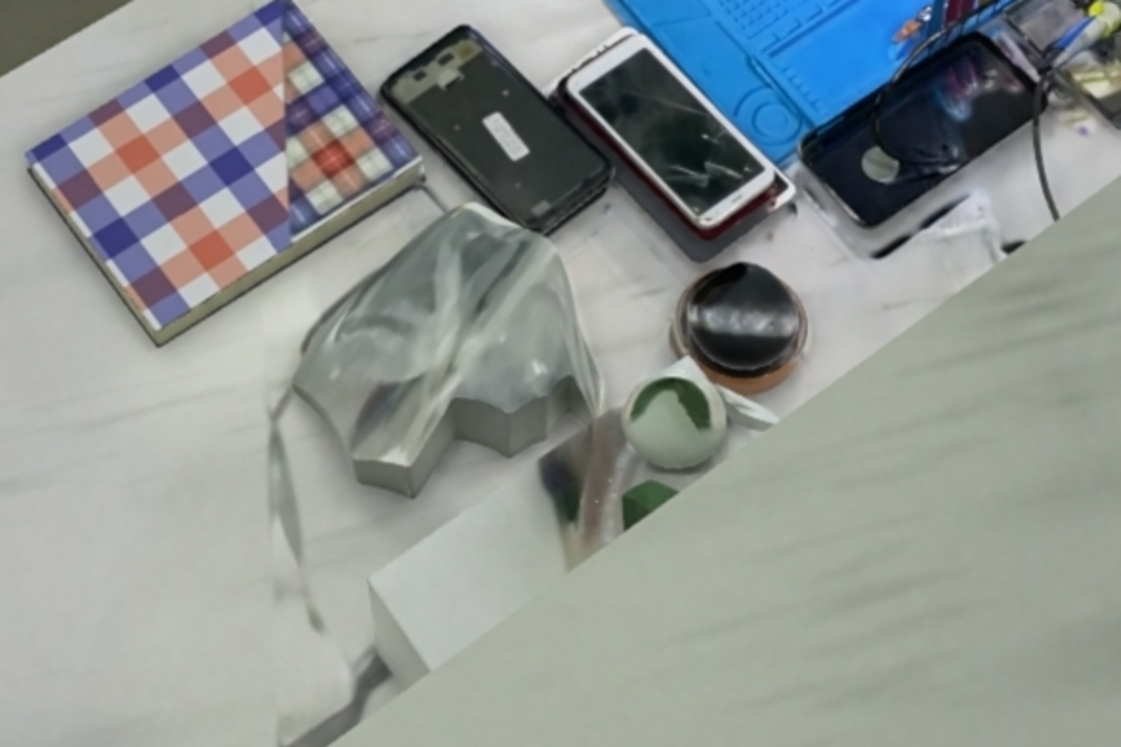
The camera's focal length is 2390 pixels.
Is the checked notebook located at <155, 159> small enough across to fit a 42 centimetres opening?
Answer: yep
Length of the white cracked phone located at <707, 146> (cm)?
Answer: 15
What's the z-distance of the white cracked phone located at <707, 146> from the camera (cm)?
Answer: 159
